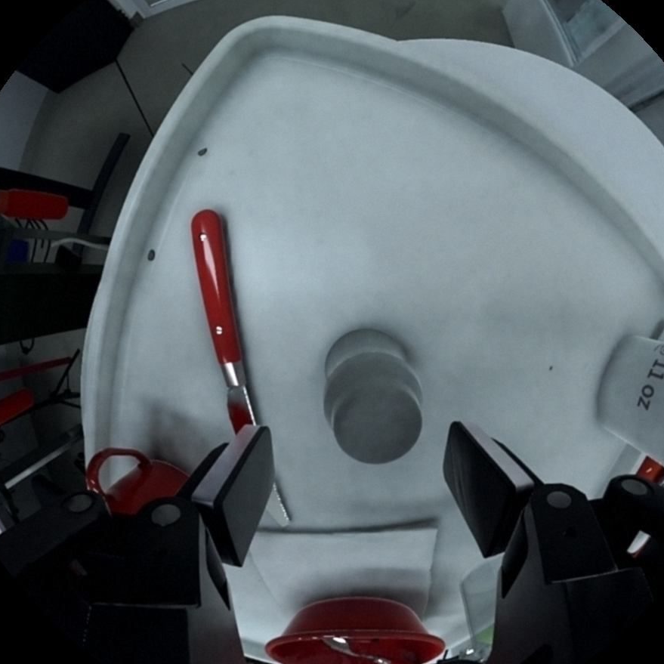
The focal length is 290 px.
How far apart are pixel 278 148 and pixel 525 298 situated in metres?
0.167

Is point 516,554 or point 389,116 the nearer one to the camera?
point 516,554

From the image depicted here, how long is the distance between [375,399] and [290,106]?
0.542ft

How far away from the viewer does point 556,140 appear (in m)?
0.102

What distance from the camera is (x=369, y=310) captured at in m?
0.148

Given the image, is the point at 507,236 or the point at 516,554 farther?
the point at 507,236

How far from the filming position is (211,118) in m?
0.132

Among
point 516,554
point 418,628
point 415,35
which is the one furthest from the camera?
point 415,35

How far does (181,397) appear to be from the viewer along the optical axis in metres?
0.162

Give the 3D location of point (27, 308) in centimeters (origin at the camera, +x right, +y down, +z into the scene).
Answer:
(-28.8, -1.9, 15.9)

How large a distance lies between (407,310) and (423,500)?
0.424 feet

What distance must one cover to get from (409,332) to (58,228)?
65.81 inches

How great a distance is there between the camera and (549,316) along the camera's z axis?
5.56 inches

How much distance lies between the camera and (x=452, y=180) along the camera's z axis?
0.438 ft

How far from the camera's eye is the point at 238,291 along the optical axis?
0.492 ft

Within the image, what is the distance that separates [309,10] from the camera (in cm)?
67.9

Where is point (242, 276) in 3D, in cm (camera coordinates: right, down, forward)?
(-4.9, -3.0, 14.9)
